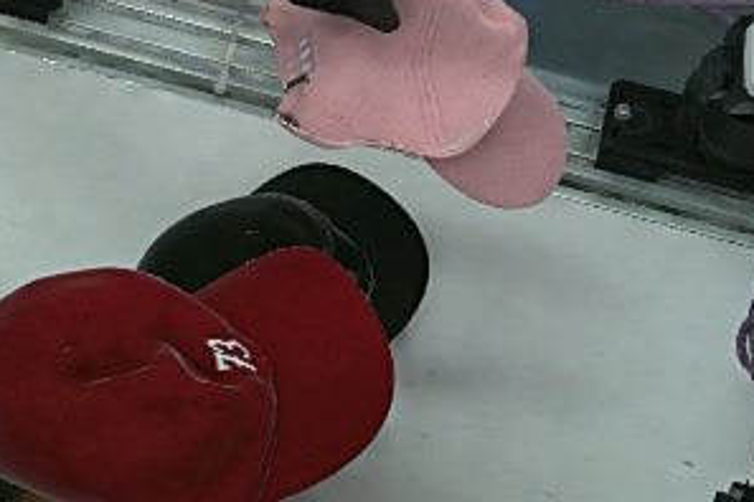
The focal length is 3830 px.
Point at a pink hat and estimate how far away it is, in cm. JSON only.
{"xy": [377, 79], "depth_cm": 244.8}
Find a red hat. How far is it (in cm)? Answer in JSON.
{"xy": [270, 409], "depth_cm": 237.3}
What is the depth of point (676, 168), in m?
2.821
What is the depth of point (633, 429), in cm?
268.0
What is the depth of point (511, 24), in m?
2.421
